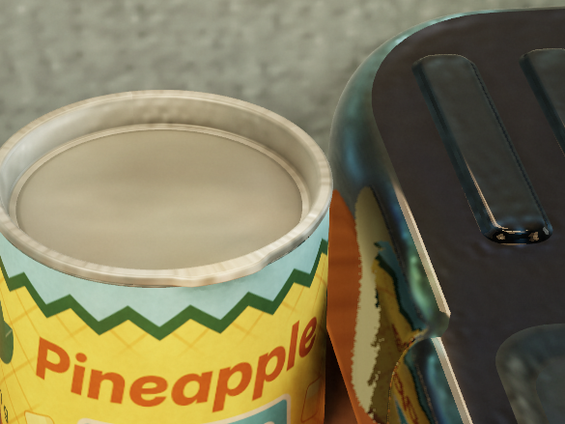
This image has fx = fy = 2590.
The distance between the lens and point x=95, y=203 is 50.2 cm.
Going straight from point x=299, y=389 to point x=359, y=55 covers 11.3 cm.
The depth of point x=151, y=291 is 47.4 cm.
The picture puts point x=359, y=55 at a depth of 59.2 cm.
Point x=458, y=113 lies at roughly 52.3 cm from the camera.
